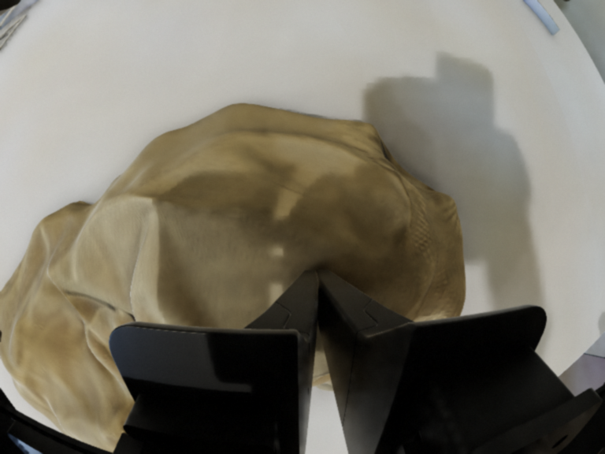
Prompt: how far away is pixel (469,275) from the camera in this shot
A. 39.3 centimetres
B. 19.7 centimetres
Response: B

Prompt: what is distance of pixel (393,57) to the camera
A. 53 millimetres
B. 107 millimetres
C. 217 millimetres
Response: C

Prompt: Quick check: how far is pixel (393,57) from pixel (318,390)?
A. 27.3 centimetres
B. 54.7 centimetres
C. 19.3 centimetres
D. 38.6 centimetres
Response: A

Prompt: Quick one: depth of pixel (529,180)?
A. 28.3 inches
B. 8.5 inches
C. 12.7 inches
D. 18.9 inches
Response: B

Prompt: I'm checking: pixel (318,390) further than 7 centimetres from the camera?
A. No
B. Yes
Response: B

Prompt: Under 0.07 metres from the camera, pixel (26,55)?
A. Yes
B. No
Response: B

